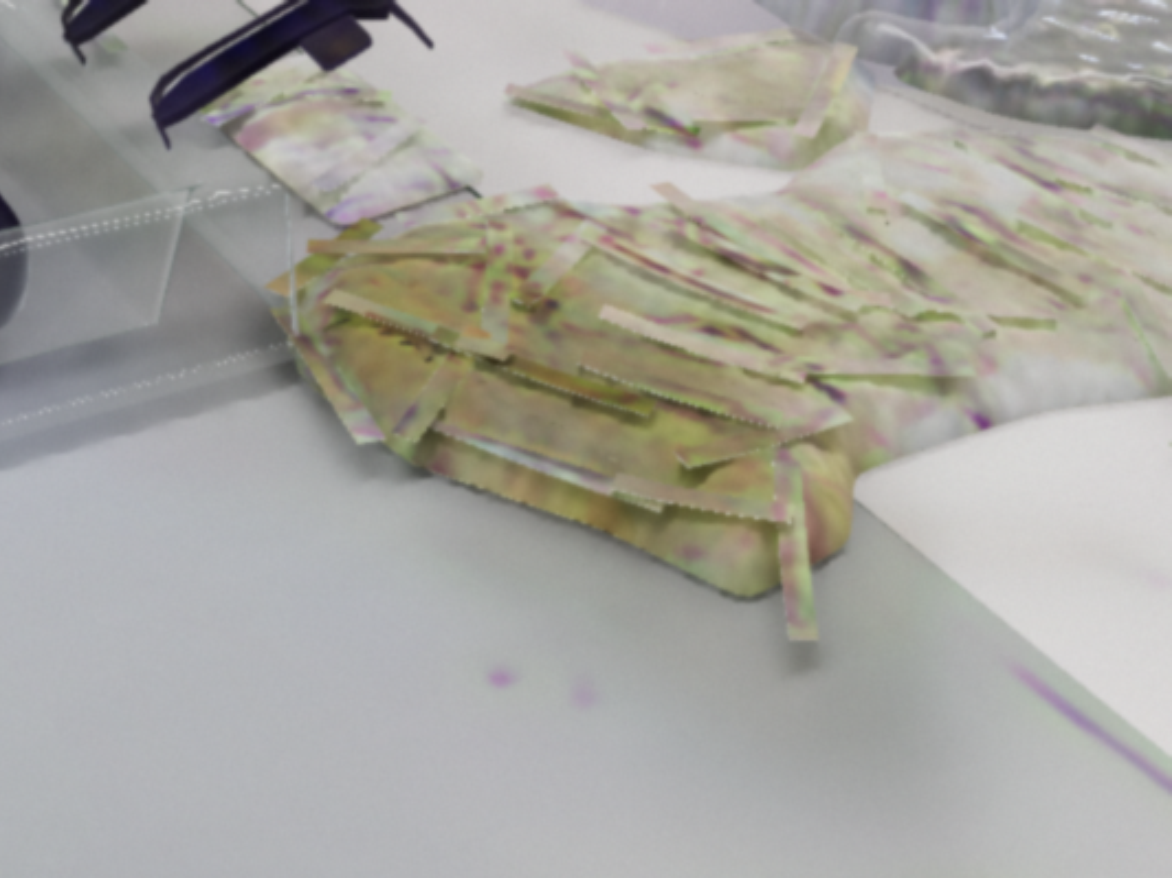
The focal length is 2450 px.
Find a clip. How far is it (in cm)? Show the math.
Location: (341, 36)
Opposite edges: (151, 105), (401, 8)
Apparent size = sqrt((401 - 151)**2 + (105 - 8)**2) = 268 px
Actual size ~ 3.7 cm
Distance from the camera = focal length * actual size / apparent size = 2450 * 3.7 / 268 = 33.8 cm
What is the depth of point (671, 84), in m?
0.40
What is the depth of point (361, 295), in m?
0.33
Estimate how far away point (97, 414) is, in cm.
31.6
